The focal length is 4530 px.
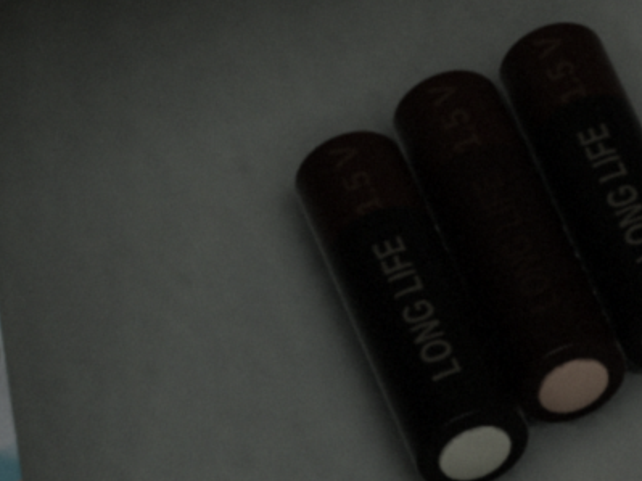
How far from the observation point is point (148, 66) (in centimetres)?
58.7

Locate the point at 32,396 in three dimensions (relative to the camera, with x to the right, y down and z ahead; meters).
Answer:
(-0.035, 0.019, 0.550)

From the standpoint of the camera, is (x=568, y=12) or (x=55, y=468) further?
(x=568, y=12)

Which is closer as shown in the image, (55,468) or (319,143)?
(55,468)

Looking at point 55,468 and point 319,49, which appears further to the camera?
point 319,49

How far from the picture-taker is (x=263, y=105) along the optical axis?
0.582m

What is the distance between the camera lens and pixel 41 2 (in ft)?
1.957

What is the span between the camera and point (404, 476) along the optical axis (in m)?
0.539

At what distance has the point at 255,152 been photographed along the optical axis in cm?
57.6

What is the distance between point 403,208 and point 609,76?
3.4cm

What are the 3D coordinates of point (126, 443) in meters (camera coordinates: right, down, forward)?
(-0.023, 0.024, 0.544)

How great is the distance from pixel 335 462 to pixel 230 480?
1.3 cm

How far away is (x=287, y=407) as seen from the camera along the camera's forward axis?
21.53 inches

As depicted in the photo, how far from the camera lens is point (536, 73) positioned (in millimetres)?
565

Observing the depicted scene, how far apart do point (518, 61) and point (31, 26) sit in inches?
2.68

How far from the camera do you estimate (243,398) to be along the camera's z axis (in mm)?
548

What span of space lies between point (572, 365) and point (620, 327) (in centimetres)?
1.0
